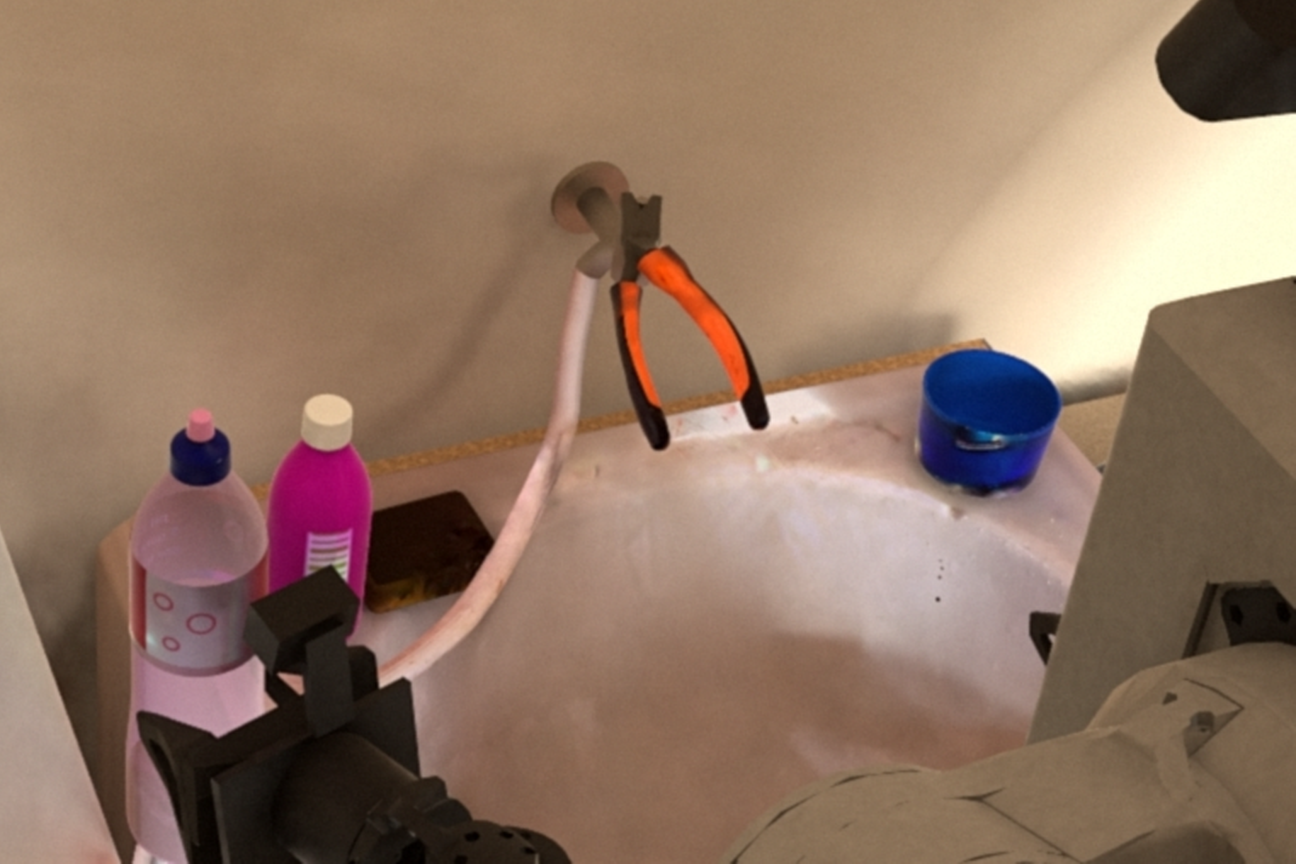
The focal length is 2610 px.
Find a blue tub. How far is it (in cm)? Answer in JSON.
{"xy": [978, 439], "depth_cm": 176.8}
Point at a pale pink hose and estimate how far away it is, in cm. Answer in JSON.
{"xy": [487, 592], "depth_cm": 163.1}
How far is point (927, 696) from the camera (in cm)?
183.0
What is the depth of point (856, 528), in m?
1.819
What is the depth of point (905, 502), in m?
1.803
